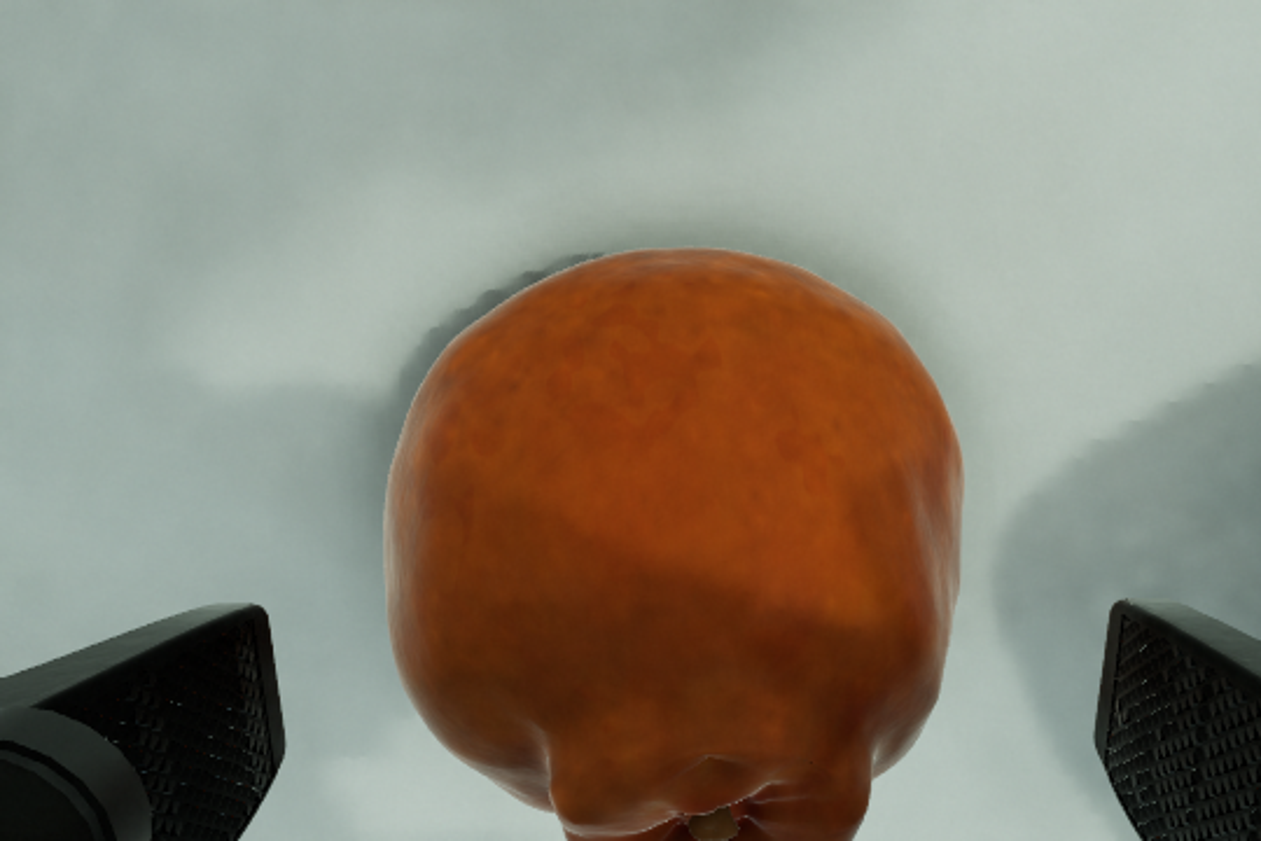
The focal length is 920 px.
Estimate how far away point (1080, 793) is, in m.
0.21
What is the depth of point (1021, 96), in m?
0.13
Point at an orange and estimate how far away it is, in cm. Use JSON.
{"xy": [732, 533], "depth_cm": 10.2}
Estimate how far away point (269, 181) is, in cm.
13.4
